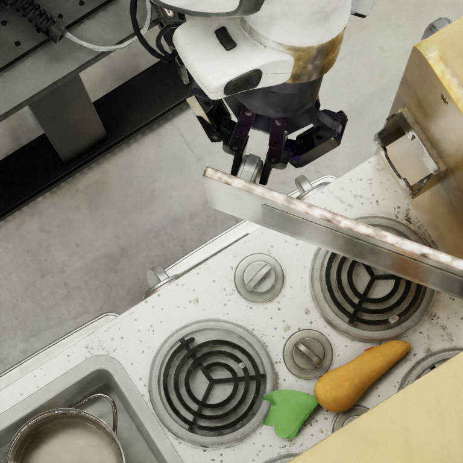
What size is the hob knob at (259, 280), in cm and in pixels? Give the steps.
Real span ≈ 3.5 cm
Edges: (259, 260), (259, 293)
Span in pixels = 293 − 260 = 33 px
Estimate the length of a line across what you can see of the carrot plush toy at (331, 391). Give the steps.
Real span ≈ 15.2 cm
Edges: (262, 423), (394, 364)
Span in pixels = √((394 − 262)² + (423 − 364)²) = 145 px
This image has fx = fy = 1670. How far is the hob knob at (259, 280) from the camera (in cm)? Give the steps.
Depth = focal length × real span ÷ span in pixels = 1670 × 3.5 ÷ 33 = 177.1 cm
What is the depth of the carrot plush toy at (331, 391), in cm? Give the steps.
Depth = focal length × real span ÷ span in pixels = 1670 × 15.2 ÷ 145 = 175.1 cm
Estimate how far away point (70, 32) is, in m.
1.68
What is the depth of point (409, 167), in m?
1.67
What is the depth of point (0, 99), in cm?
167.1
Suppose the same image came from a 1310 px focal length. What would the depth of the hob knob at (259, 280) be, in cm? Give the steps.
Depth = focal length × real span ÷ span in pixels = 1310 × 3.5 ÷ 33 = 138.9 cm
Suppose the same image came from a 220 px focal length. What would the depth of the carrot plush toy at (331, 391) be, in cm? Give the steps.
Depth = focal length × real span ÷ span in pixels = 220 × 15.2 ÷ 145 = 23.1 cm
